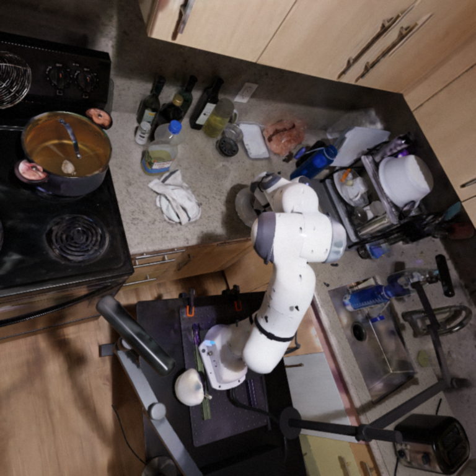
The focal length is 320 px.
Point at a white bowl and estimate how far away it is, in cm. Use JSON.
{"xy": [408, 180], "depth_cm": 141.1}
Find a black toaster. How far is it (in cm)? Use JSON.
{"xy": [443, 437], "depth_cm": 124.6}
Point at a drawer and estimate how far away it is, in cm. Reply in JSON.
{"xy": [133, 282], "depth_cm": 157.6}
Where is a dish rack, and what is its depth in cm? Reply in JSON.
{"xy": [344, 207], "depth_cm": 176.1}
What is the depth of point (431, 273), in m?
1.241
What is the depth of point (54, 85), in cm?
95.1
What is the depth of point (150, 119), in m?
1.299
